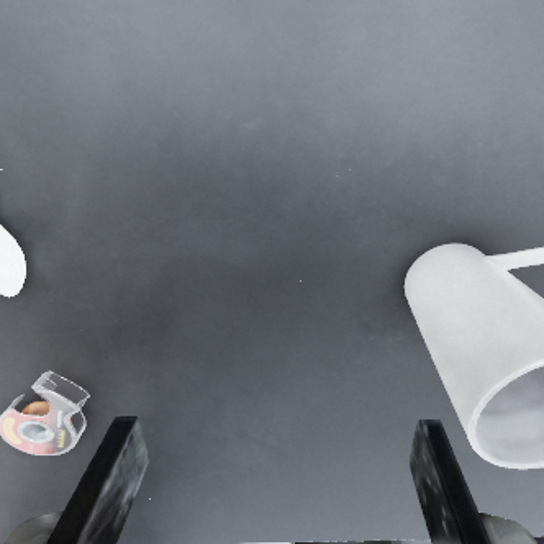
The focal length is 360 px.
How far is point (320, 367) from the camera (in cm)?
33.3
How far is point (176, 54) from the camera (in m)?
0.22
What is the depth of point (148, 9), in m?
0.21
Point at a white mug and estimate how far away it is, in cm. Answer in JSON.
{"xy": [541, 369], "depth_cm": 23.5}
